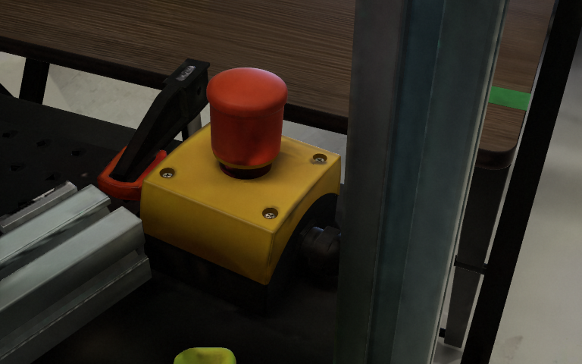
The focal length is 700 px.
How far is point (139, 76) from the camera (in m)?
0.538
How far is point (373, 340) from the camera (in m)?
0.230
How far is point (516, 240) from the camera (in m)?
0.783
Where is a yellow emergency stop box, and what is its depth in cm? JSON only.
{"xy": [204, 202], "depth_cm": 32.7}
